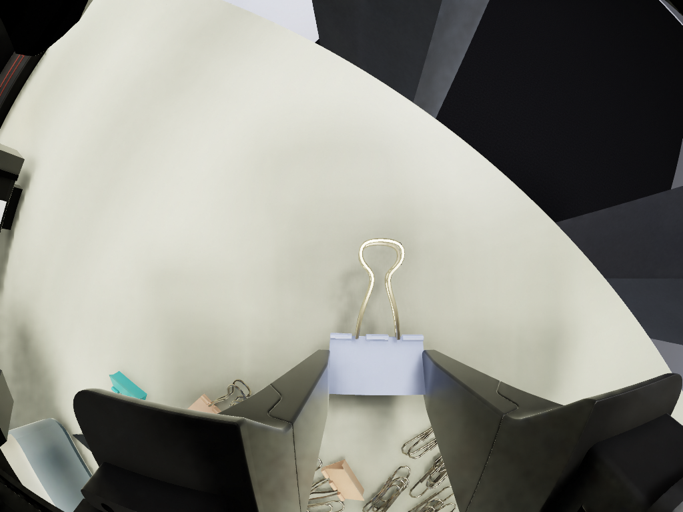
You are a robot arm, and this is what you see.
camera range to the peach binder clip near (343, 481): 11.6 centimetres
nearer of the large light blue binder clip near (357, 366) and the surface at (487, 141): The large light blue binder clip near (357, 366)
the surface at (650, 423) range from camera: 3.2 centimetres
